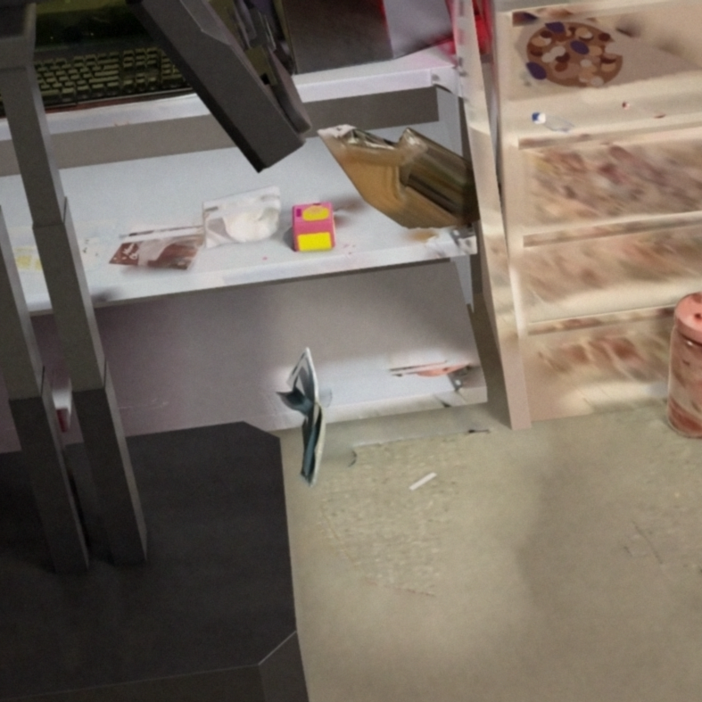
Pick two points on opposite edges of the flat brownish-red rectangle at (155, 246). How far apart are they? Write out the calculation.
Actual span ≈ 15.4 cm
Endpoints: (121, 244), (201, 249)
Span in pixels = sqrt((201 - 121)^2 + (249 - 244)^2) = 80 px
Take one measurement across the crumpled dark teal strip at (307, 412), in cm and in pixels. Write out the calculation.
Actual span ≈ 24.2 cm
Endpoints: (300, 356), (316, 482)
Span in pixels = sqrt((316 - 300)^2 + (482 - 356)^2) = 127 px
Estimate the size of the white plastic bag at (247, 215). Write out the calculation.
Actual span ≈ 14.3 cm
Endpoints: (203, 225), (280, 209)
Span in pixels = sqrt((280 - 203)^2 + (225 - 209)^2) = 79 px
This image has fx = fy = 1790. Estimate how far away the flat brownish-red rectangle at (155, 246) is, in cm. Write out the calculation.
Depth = focal length * actual span / span in pixels = 1790 * 15.4 / 80 = 344.6 cm
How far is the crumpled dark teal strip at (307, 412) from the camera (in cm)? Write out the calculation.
Depth = focal length * actual span / span in pixels = 1790 * 24.2 / 127 = 341.1 cm
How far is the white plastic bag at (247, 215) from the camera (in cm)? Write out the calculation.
Depth = focal length * actual span / span in pixels = 1790 * 14.3 / 79 = 324.0 cm
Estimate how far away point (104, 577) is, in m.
2.86
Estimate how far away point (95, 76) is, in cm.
300.0
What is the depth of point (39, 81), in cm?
300.2
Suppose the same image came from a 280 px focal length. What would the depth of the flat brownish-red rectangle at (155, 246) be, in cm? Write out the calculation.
Depth = focal length * actual span / span in pixels = 280 * 15.4 / 80 = 53.9 cm
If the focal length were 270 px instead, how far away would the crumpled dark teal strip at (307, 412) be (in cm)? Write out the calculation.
Depth = focal length * actual span / span in pixels = 270 * 24.2 / 127 = 51.4 cm
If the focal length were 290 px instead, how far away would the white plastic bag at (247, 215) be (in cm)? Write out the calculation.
Depth = focal length * actual span / span in pixels = 290 * 14.3 / 79 = 52.5 cm
